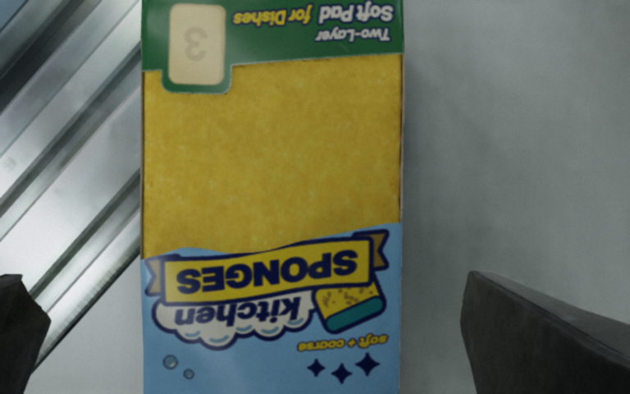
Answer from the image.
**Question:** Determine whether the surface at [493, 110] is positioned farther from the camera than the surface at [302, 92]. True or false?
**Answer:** True.

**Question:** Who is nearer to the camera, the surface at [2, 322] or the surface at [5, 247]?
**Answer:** The surface at [2, 322].

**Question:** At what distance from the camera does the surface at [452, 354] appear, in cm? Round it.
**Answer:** Roughly 25 centimeters.

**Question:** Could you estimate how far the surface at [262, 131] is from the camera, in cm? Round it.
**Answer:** Roughly 18 centimeters.

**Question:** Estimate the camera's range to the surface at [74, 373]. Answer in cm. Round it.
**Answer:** Roughly 25 centimeters.

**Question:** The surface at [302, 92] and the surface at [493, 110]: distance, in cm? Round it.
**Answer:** Roughly 9 centimeters.

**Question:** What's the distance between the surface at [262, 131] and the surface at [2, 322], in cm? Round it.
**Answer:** Roughly 8 centimeters.

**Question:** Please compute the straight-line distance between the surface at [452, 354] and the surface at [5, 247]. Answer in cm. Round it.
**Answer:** Roughly 17 centimeters.

